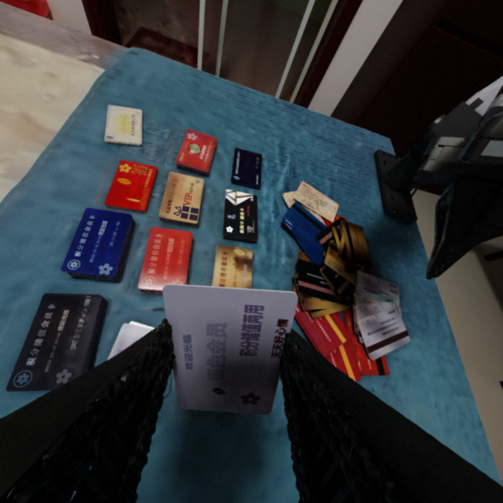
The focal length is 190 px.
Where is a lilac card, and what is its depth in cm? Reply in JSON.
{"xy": [242, 378], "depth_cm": 9.9}
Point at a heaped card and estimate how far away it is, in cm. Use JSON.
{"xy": [373, 369], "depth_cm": 26.7}
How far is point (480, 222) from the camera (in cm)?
14.3
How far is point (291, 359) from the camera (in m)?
0.08
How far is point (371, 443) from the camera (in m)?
0.04
